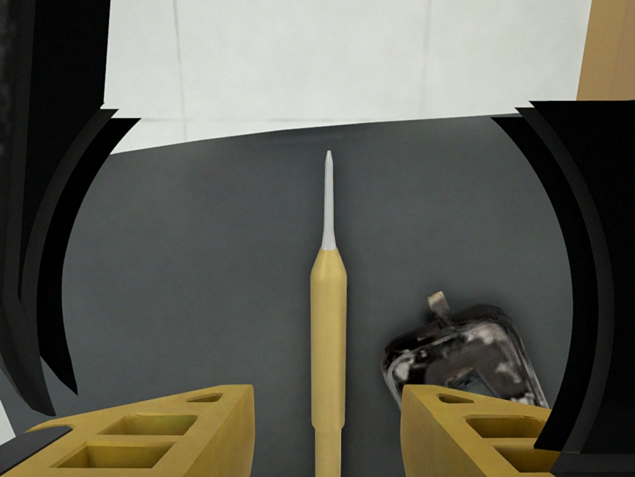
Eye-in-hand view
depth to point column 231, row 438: 7.9 cm
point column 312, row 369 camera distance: 14.2 cm
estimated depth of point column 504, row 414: 7.6 cm
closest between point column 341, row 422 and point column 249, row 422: Point column 249, row 422
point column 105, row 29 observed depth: 1.6 cm
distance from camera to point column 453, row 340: 13.8 cm
